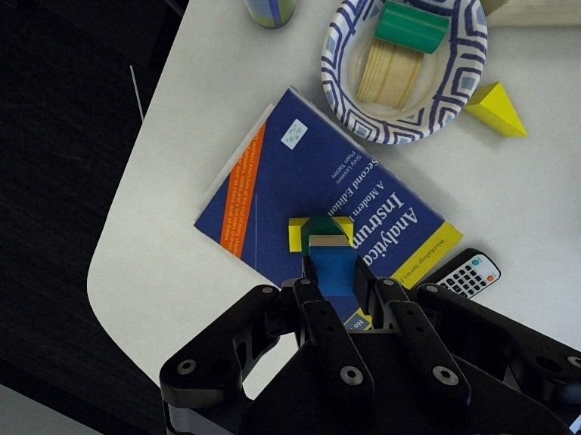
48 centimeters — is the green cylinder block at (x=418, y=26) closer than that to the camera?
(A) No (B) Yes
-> B
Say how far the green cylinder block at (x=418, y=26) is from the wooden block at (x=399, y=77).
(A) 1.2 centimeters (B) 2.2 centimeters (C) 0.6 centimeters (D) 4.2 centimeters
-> D
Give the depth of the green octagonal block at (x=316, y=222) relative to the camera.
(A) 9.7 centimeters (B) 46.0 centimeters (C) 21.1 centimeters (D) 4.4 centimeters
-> C
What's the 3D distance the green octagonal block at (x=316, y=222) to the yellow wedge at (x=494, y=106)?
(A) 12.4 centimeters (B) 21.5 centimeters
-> B
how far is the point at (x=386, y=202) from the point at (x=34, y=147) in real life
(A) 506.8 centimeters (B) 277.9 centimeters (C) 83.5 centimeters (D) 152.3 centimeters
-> D
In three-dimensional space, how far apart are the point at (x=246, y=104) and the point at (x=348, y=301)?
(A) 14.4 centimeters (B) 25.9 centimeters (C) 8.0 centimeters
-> B
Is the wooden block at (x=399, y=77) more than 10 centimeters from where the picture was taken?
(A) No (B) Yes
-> B
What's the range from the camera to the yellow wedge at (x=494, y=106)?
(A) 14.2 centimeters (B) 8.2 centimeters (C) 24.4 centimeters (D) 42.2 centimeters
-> C
